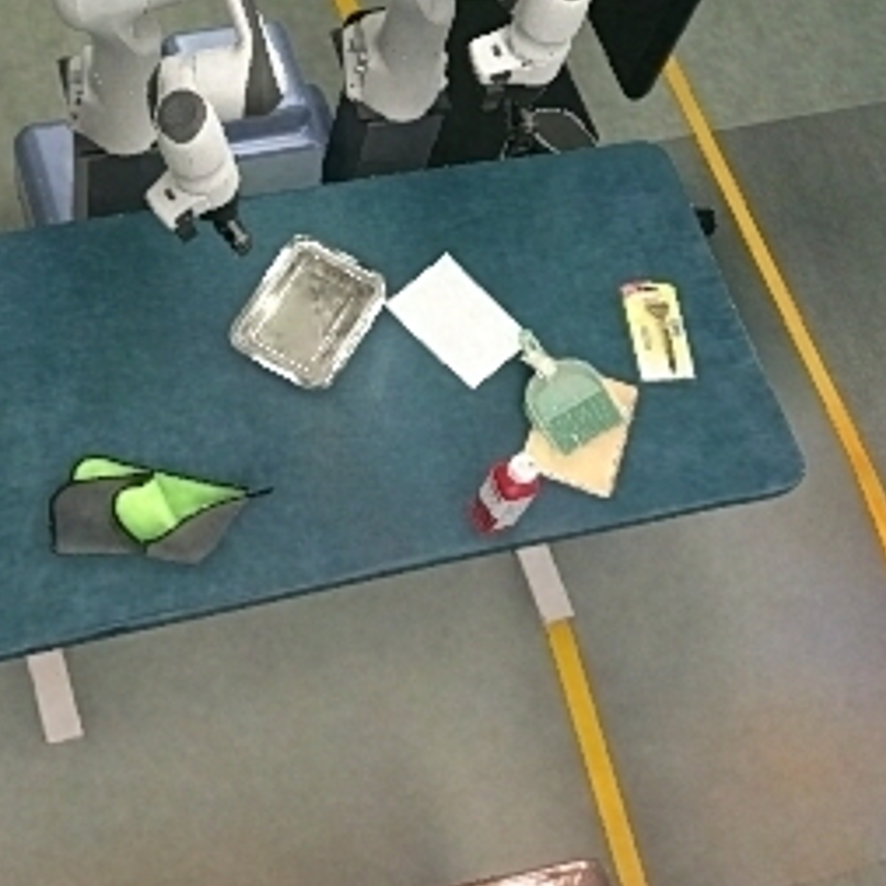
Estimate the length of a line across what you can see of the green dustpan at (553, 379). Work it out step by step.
Actual size ~ 21.3 cm
Edges: (518, 330), (595, 437)
Size in the image = sqrt((595 - 518)**2 + (437 - 330)**2) = 132 px
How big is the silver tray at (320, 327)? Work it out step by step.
Actual size ~ 18.8 cm
Edges: (263, 282), (359, 342)
Size in the image = sqrt((359 - 263)**2 + (342 - 282)**2) = 113 px
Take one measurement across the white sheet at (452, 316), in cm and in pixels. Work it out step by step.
Actual size ~ 20.0 cm
Edges: (416, 280), (500, 363)
Size in the image = sqrt((500 - 416)**2 + (363 - 280)**2) = 118 px
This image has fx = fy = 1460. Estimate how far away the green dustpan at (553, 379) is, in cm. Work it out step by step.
Depth = focal length * actual size / size in the image = 1460 * 21.3 / 132 = 235.6 cm
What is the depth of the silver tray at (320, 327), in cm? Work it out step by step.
Depth = focal length * actual size / size in the image = 1460 * 18.8 / 113 = 242.9 cm
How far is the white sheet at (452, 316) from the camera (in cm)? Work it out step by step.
Depth = focal length * actual size / size in the image = 1460 * 20.0 / 118 = 247.5 cm
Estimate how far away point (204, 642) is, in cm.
296.7
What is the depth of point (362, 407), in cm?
235.4
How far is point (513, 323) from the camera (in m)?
2.446
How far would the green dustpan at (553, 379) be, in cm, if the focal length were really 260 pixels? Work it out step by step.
Depth = focal length * actual size / size in the image = 260 * 21.3 / 132 = 42.0 cm
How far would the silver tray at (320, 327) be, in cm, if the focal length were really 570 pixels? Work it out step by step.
Depth = focal length * actual size / size in the image = 570 * 18.8 / 113 = 94.8 cm
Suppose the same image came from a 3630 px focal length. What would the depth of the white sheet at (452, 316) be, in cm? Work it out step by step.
Depth = focal length * actual size / size in the image = 3630 * 20.0 / 118 = 615.3 cm
